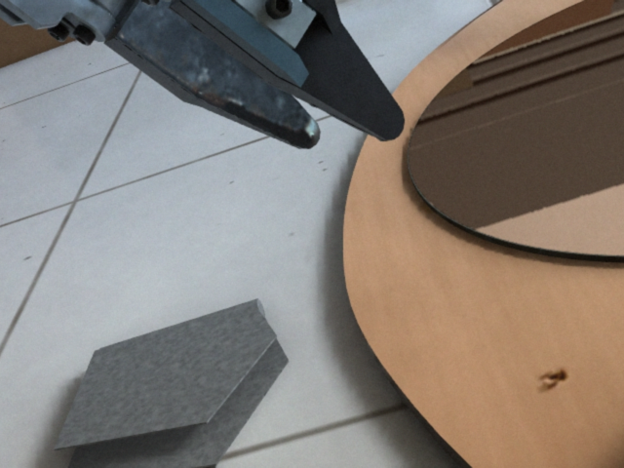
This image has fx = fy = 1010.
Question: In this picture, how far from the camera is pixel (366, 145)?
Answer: Roughly 55.0 cm.

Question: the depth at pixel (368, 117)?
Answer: Roughly 22.8 cm.

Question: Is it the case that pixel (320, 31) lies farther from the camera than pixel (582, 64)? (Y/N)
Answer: N.

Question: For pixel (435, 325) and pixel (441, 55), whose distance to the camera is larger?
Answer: Pixel (441, 55).

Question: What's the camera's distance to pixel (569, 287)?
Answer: Roughly 36.9 cm.

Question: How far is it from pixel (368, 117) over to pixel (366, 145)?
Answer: Roughly 32.3 cm.

